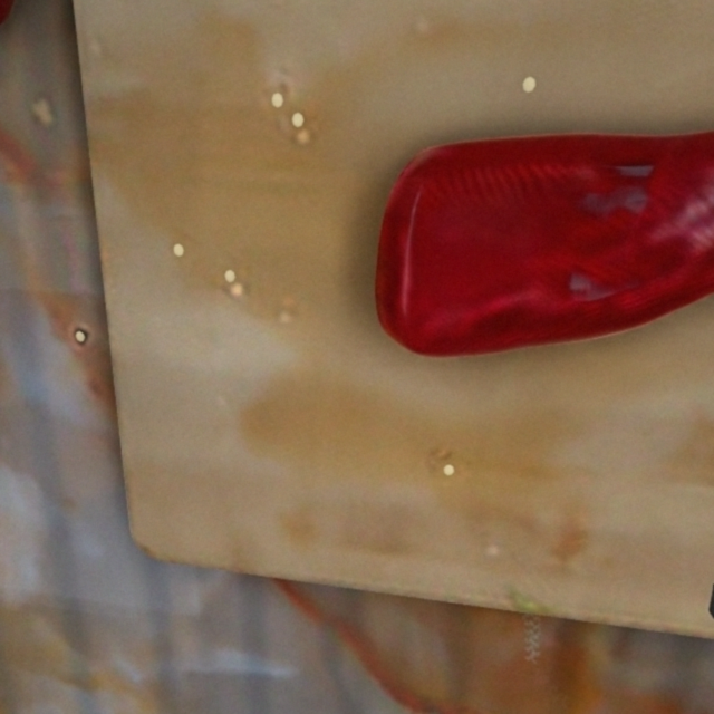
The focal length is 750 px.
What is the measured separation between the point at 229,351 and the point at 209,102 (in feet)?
0.245

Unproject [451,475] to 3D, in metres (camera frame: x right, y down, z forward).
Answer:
(0.030, 0.037, 0.238)

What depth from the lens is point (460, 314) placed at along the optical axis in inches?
7.64

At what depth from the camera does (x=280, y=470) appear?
0.820 feet

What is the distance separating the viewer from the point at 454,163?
189 millimetres

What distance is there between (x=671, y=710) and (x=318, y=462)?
6.30 inches

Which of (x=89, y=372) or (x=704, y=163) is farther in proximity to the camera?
(x=89, y=372)

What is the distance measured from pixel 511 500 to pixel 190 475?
0.108m

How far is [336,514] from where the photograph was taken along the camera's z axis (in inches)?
9.93

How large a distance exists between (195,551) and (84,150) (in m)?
0.142

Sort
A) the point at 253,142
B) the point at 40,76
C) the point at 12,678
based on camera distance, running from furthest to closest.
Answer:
1. the point at 12,678
2. the point at 40,76
3. the point at 253,142

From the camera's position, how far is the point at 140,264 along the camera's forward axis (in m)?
0.233

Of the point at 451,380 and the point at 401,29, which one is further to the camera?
the point at 451,380

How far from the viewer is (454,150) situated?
0.191 metres

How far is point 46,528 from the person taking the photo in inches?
11.85

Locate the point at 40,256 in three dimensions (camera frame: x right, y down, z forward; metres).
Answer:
(-0.107, -0.034, 0.257)

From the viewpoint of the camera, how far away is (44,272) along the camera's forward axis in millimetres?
259
